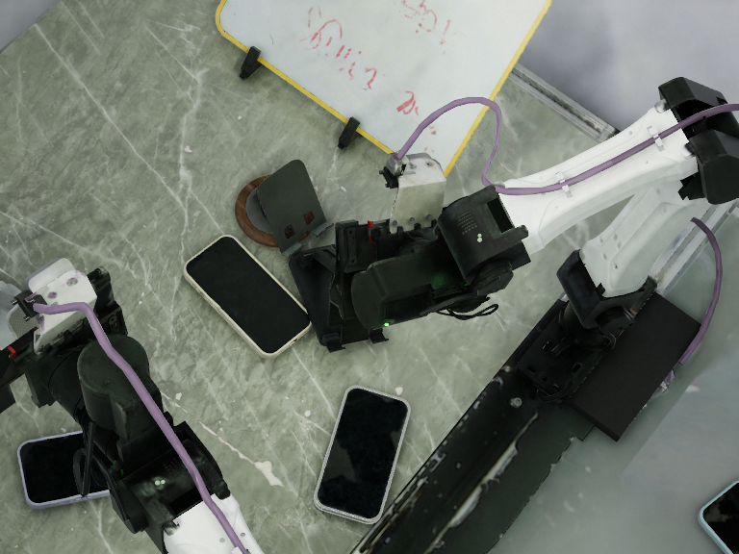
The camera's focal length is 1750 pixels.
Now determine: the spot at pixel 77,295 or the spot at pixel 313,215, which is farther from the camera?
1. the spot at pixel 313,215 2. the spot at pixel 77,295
1
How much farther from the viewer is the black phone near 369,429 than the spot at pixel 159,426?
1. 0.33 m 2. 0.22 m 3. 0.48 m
3
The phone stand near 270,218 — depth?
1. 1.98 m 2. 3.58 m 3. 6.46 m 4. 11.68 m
1
